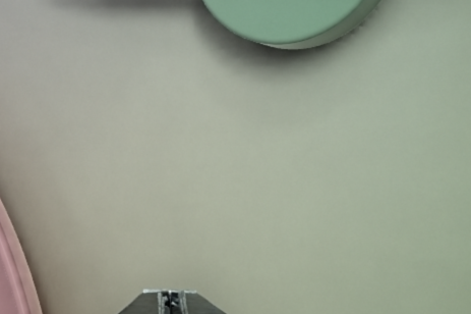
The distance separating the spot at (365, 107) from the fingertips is 5.2 centimeters.
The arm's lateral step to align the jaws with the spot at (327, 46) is 2.8 centimeters to the right.
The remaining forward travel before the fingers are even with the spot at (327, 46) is 4.5 centimeters.
